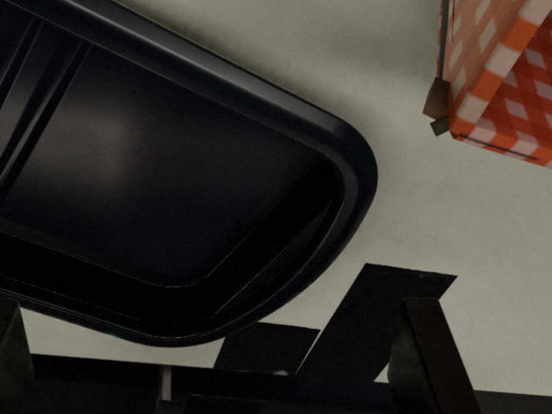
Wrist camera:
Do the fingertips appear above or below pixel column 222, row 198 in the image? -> below
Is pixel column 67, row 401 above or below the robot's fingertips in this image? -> below
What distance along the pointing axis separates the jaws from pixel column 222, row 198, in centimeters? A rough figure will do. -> 14 cm
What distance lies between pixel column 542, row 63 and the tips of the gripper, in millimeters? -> 99 mm
